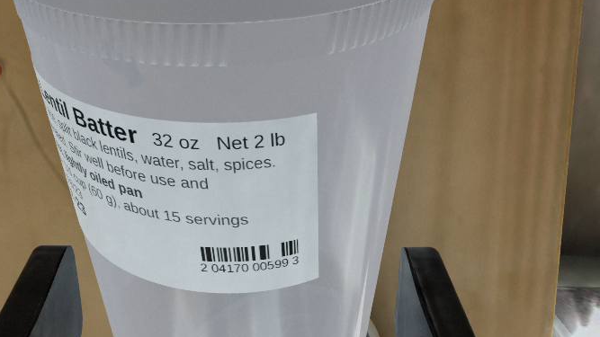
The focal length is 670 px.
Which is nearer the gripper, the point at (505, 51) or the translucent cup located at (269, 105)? The translucent cup located at (269, 105)
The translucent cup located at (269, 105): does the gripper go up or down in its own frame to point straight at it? Up
